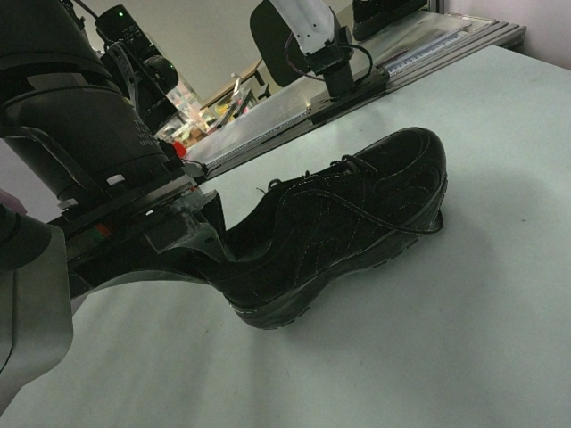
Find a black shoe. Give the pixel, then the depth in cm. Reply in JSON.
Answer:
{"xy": [302, 237], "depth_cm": 16.3}

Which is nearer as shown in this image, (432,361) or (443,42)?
(432,361)

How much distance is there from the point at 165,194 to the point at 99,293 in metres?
0.720

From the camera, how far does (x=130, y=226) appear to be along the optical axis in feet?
0.264

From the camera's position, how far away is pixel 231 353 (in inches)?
9.71

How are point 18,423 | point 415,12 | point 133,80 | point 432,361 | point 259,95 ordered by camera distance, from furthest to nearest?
1. point 259,95
2. point 415,12
3. point 18,423
4. point 133,80
5. point 432,361

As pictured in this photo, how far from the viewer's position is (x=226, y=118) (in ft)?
3.709

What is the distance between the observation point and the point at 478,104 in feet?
0.946

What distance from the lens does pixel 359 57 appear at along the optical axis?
0.637m

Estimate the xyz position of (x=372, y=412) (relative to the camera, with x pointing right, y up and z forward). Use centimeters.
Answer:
(7.0, -16.0, 15.6)

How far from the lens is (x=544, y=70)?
0.267 metres

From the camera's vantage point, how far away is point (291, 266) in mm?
166

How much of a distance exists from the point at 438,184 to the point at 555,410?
0.165 metres

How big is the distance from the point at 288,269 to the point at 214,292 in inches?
8.65

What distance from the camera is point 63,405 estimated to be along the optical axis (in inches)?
13.68

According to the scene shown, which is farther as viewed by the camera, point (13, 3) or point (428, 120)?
point (428, 120)

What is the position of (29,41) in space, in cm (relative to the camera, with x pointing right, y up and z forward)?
(-10.6, 7.1, 8.0)

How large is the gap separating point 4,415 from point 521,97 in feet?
3.673
